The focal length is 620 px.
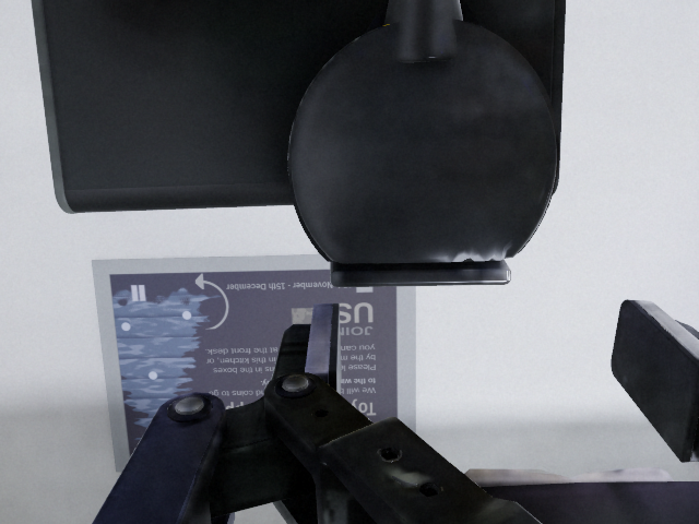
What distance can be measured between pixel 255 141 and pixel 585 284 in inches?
19.03

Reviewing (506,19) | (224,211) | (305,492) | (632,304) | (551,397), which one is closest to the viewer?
(305,492)

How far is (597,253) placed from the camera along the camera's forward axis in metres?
0.603

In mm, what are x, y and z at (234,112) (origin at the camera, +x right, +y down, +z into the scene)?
(-39, -51, 209)

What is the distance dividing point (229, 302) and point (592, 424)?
394 millimetres

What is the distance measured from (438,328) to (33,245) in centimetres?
40.5

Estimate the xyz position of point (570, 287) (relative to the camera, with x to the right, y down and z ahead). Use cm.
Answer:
(21.9, 2.5, 61.0)

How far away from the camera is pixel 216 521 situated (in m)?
0.111

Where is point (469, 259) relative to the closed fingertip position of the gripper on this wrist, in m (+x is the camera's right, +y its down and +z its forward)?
(0.000, -0.017, 0.007)

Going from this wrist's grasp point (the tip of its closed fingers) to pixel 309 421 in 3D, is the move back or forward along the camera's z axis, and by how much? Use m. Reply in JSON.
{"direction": "back", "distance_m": 0.064}

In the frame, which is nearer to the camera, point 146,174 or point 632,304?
point 632,304

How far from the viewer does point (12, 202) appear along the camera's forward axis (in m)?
0.590

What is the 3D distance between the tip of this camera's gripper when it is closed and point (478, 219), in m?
0.028

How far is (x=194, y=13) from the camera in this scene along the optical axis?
0.203 metres

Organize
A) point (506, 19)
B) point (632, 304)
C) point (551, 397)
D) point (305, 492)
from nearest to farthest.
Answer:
point (305, 492)
point (632, 304)
point (506, 19)
point (551, 397)

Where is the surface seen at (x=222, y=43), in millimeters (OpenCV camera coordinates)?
(-42, -73, 205)

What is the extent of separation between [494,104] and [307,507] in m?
0.111

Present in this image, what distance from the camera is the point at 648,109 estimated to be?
57.3 centimetres

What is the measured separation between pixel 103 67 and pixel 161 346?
452mm

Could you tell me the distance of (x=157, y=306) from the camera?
0.610 m

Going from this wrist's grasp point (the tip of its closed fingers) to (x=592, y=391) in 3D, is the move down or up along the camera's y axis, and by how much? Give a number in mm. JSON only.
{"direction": "down", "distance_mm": 117}

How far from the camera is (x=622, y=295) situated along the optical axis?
612 millimetres

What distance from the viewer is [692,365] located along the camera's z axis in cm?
12.3

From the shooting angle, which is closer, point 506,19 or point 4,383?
point 506,19

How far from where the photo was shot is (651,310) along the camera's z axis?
146 mm

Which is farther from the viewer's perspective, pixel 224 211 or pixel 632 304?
pixel 224 211

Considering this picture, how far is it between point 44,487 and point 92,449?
7.1cm
